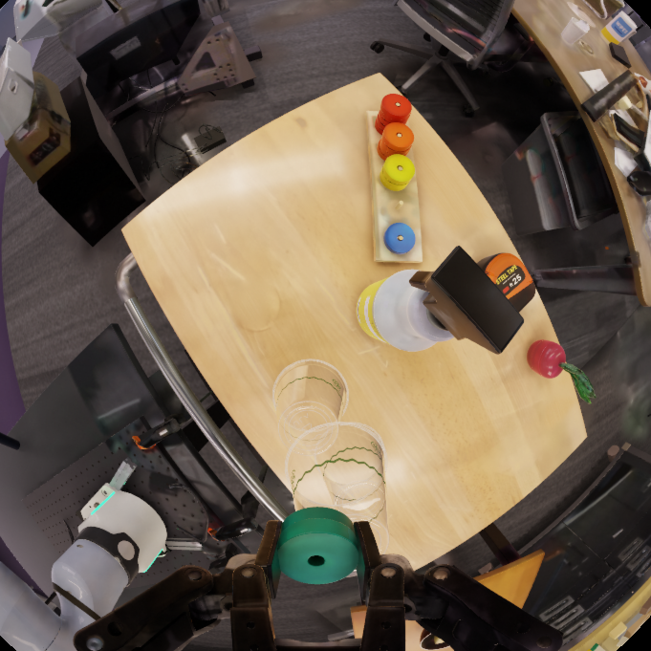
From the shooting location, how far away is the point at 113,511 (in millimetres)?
372

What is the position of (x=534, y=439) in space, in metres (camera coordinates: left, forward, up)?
(-0.332, 0.385, -0.180)

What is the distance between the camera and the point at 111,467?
448 mm

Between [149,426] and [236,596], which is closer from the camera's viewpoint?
[236,596]

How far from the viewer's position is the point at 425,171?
361mm

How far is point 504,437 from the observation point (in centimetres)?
38.2

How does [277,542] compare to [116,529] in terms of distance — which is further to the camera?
[116,529]

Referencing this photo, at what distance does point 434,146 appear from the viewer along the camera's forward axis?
360mm

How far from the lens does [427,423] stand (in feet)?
1.236

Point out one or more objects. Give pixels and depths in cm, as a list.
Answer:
- green disc (303, 516): 12.0 cm
- red radish (549, 365): 32.8 cm

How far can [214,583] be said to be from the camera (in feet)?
0.257

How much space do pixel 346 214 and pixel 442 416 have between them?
0.289 m

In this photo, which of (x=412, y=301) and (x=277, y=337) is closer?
(x=412, y=301)

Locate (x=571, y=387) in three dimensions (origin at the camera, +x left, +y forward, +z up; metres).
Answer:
(-0.402, 0.383, -0.102)

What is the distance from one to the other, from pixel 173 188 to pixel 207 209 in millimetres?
66

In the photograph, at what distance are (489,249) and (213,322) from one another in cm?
37.6

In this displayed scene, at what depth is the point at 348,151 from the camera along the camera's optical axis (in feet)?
1.172

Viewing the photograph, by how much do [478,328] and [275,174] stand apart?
1.075 feet
